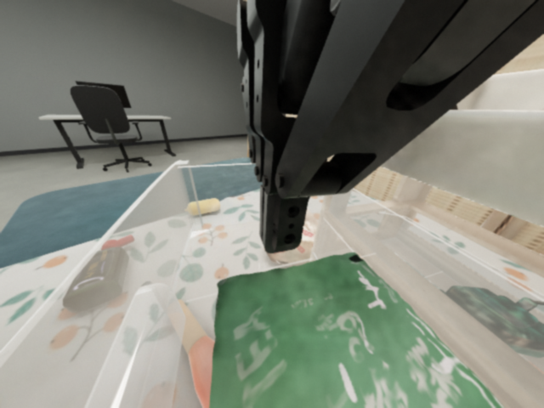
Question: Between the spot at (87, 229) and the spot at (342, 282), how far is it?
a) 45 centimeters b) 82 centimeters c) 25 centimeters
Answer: a) 45 centimeters

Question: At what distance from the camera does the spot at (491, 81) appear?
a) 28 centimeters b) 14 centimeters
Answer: b) 14 centimeters

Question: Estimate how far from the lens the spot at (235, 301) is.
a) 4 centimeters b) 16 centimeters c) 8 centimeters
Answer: c) 8 centimeters

